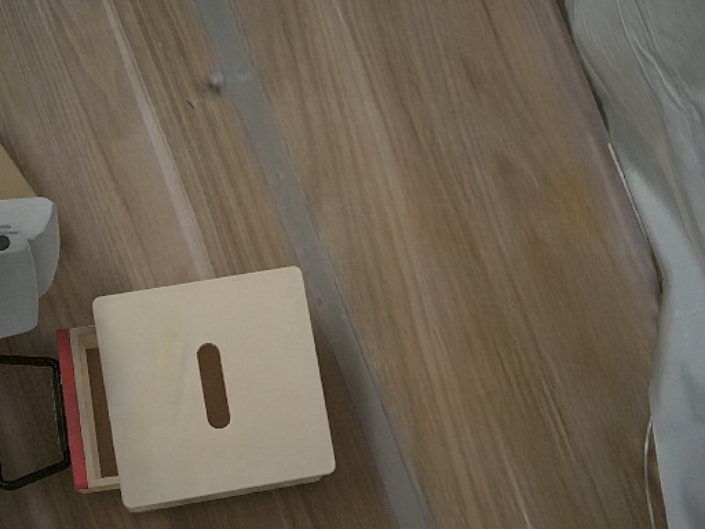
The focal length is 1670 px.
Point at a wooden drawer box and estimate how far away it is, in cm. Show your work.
Pixel: (214, 390)
Opposite edges: (55, 415), (319, 371)
Span in pixels = √((319 − 55)² + (415 − 371)²) = 268 px
True span ≈ 19.6 cm
Distance from the camera = focal length × true span / span in pixels = 1670 × 19.6 / 268 = 122.1 cm
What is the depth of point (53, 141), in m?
1.29
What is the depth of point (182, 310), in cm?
117.3
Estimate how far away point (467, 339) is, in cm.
130.3
